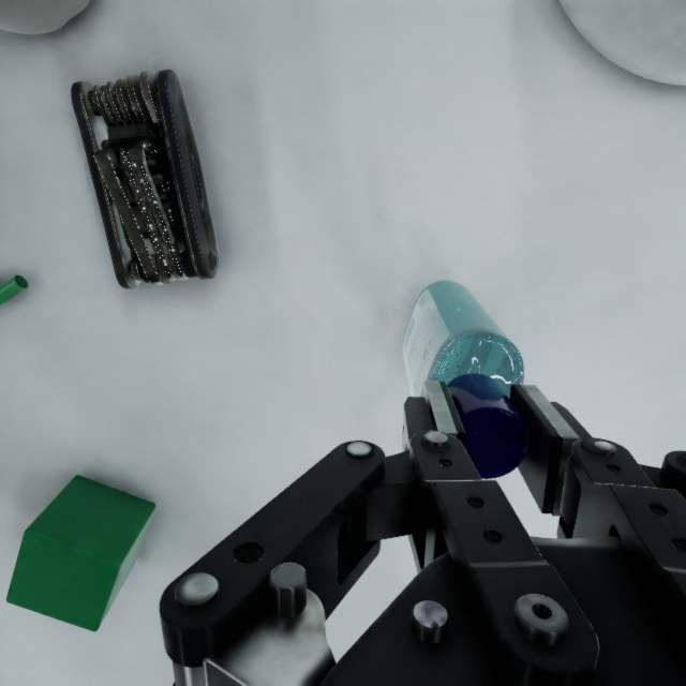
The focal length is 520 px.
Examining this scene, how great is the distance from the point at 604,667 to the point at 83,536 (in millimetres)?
262

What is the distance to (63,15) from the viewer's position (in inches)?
8.28

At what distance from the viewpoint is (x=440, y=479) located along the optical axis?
0.106 m

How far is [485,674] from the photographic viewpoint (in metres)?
0.068

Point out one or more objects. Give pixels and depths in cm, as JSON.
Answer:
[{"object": "green block", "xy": [103, 542], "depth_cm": 26.5}, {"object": "green tube", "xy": [12, 284], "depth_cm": 25.7}]

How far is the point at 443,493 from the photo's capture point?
94 millimetres

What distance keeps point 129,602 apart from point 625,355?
329 mm

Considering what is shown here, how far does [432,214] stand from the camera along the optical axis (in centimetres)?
24.6

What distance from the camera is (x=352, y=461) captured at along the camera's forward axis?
0.372ft

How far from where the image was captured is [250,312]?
0.265m

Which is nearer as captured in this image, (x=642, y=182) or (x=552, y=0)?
(x=552, y=0)

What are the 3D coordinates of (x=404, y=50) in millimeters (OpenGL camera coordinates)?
(27, 126, -224)

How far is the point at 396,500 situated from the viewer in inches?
4.51

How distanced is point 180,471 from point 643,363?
0.841 feet

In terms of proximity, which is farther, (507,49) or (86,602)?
(86,602)

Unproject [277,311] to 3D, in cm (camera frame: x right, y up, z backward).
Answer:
(-3.3, 1.6, -26.5)

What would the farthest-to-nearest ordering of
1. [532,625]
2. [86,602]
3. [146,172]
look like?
[86,602], [146,172], [532,625]

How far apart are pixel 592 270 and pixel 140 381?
237mm
